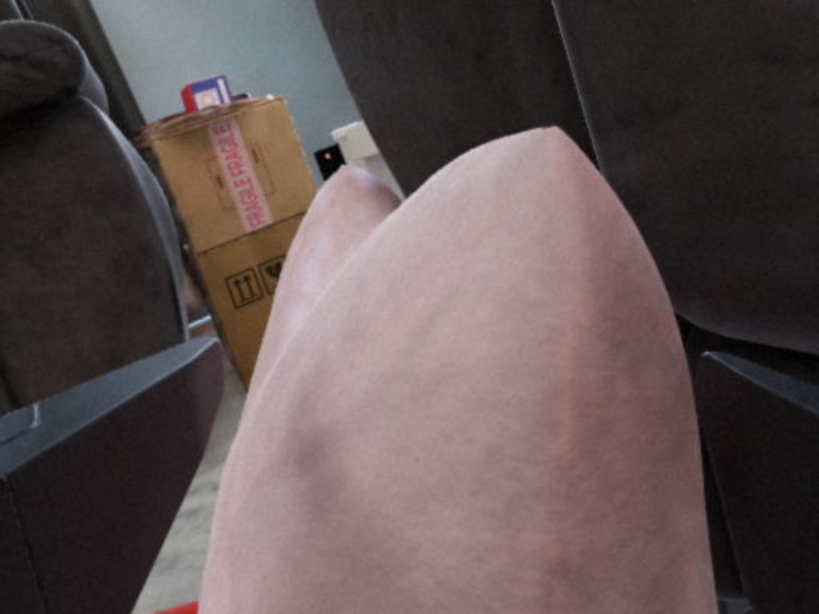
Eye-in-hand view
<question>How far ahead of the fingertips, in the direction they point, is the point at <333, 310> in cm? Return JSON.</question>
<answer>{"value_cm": 0.6}</answer>
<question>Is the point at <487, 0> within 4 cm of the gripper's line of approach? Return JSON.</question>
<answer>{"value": false}</answer>
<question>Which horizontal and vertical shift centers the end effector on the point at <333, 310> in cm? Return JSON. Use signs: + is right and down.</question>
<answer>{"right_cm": -2.3, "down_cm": -1.0}</answer>
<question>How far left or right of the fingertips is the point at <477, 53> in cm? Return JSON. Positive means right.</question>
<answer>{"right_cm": 1.8}</answer>
